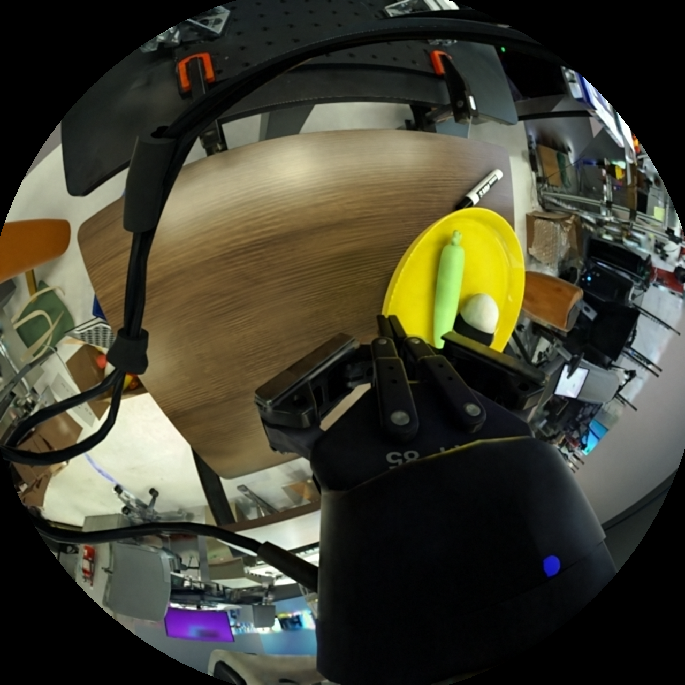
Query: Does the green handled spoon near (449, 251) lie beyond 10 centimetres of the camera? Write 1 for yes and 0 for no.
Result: 1
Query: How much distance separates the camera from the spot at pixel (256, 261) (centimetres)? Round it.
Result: Roughly 24 centimetres from the viewpoint.
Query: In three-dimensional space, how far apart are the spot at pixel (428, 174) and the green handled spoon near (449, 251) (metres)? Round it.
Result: The distance is about 0.18 metres.
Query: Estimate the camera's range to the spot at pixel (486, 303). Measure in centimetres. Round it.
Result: Its depth is about 18 centimetres.
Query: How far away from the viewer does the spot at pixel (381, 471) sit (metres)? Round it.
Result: 0.06 metres from the camera.
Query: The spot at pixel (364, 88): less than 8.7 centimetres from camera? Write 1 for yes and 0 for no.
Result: 0
